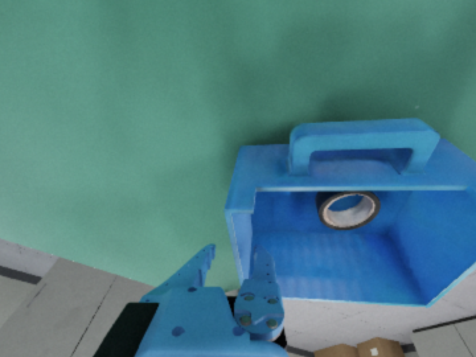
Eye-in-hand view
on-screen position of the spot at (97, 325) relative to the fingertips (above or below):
below
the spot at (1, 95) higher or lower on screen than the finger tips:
higher
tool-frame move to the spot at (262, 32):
0.020 m right, then 0.148 m up, then 0.005 m forward
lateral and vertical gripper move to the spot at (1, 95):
0.190 m left, then 0.116 m up
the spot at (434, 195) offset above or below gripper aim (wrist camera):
0.040 m up
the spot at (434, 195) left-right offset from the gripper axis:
0.161 m right
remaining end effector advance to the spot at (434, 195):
0.011 m
